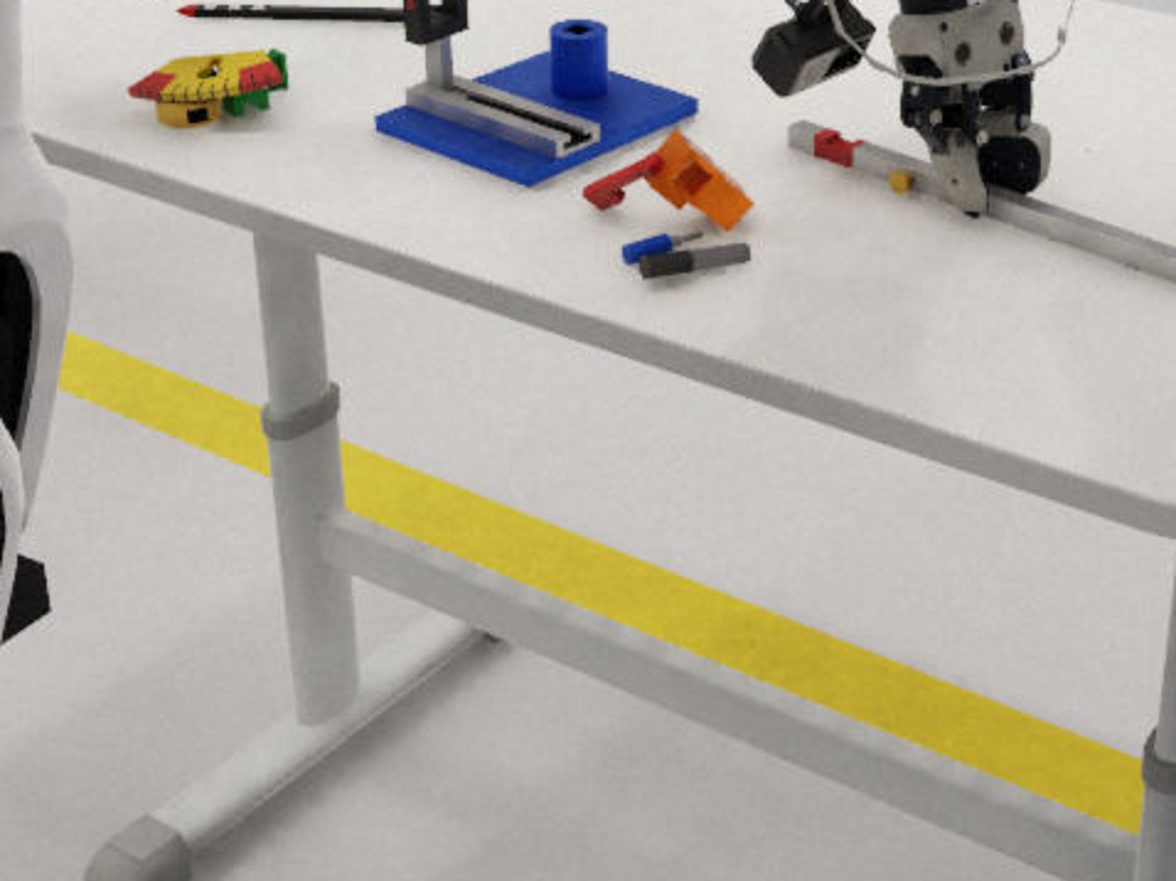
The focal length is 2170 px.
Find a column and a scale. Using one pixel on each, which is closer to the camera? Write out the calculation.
Column: at (1088, 230), depth ≈ 117.2 cm
Scale: at (188, 77), depth ≈ 132.5 cm
Depths: 117.2 < 132.5
Closer to the camera: column
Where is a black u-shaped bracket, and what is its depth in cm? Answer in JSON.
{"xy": [439, 47], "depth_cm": 131.1}
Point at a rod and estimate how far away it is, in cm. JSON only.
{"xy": [350, 13], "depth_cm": 148.9}
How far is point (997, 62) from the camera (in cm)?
118.5
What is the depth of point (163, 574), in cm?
214.4
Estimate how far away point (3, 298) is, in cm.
85.8
